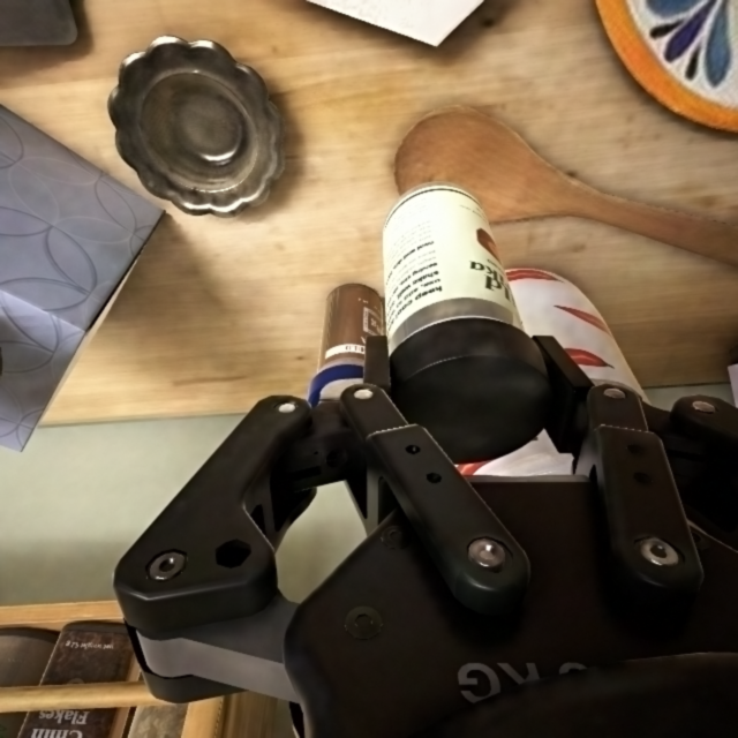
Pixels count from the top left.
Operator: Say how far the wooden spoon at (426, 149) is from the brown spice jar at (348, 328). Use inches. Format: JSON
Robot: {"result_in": 4.6}
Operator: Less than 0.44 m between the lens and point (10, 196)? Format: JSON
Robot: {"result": true}
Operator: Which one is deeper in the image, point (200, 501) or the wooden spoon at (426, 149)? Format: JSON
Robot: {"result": "wooden spoon at (426, 149)"}
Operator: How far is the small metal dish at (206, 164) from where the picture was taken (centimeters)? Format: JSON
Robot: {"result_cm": 29.8}
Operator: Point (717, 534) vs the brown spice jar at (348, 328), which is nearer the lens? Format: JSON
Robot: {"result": "point (717, 534)"}
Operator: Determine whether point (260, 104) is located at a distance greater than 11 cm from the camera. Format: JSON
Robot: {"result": true}
